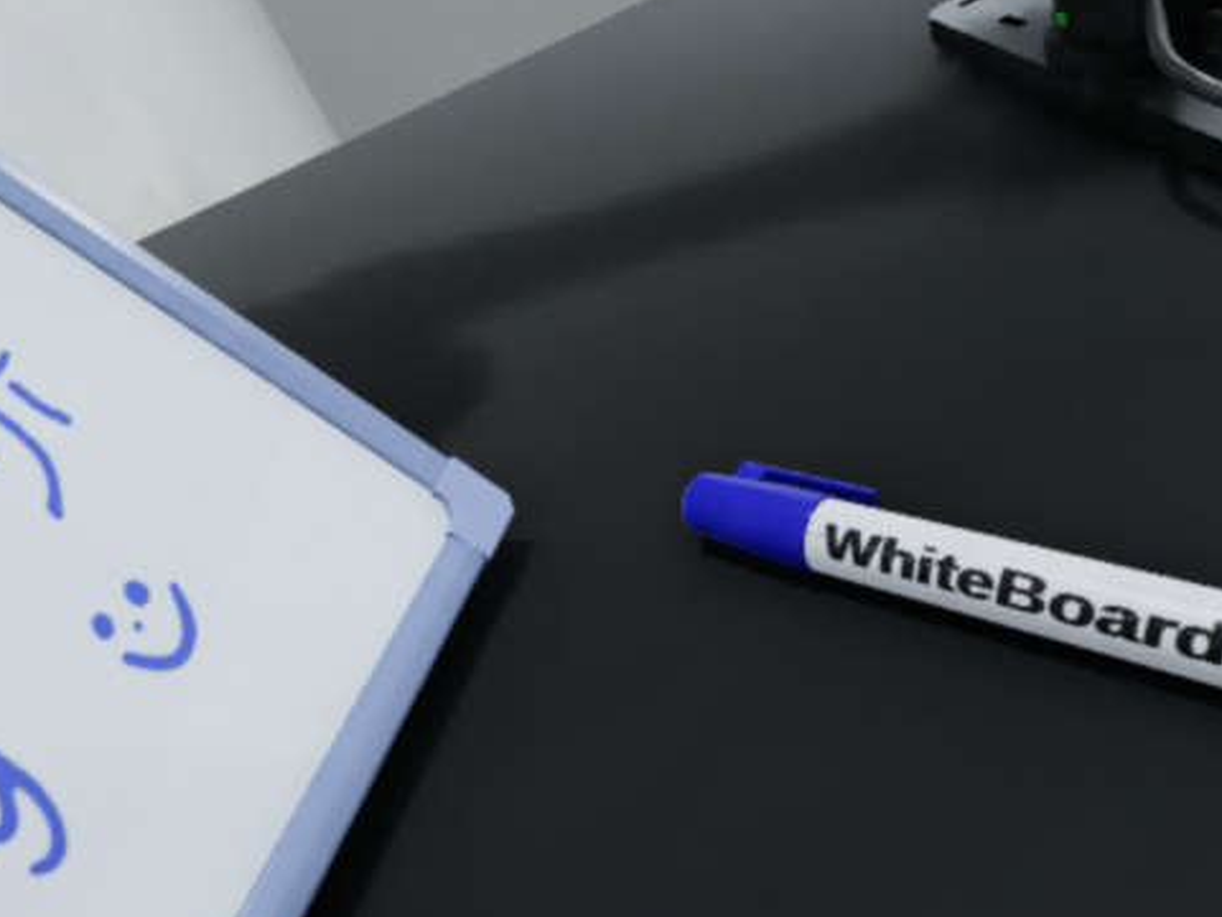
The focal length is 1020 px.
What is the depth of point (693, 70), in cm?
49.8
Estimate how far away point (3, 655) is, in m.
0.188
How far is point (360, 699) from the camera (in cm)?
22.4
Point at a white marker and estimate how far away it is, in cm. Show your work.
Position in the image: (1151, 617)
Endpoints: (1053, 638), (1073, 555)
Span in the image = sqrt((1073 - 1053)^2 + (638 - 555)^2) = 85 px
Physical span ≈ 1.6 cm
Depth = focal length * physical span / span in the image = 1020 * 1.6 / 85 = 19.2 cm
